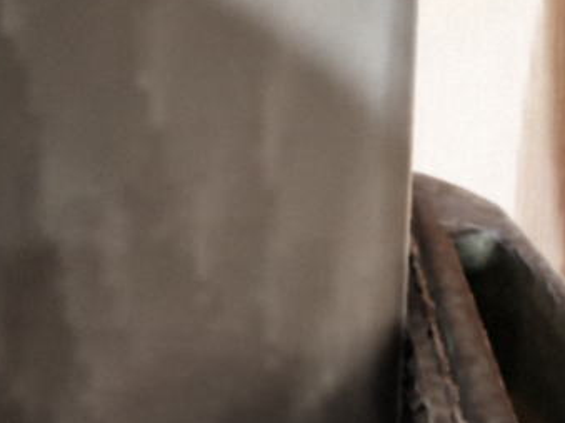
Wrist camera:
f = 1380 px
Which one is less deep in the scene, the spot at pixel (222, 223) or the spot at pixel (512, 95)?
[A] the spot at pixel (222, 223)
[B] the spot at pixel (512, 95)
-> A
what depth is the spot at pixel (105, 67) at
[A] 10.9 centimetres
[B] 27.4 centimetres
[C] 6.9 centimetres
[D] 17.3 centimetres
-> C
Give me the direct distance from the spot at pixel (195, 94) to the spot at pixel (215, 325).
-> 1.2 centimetres
how about the spot at pixel (432, 268), is it farther than 10 centimetres from the camera
[A] No
[B] Yes
-> A
How much is the distance from the spot at pixel (432, 268) to the spot at pixel (222, 223)?
-> 1.5 centimetres
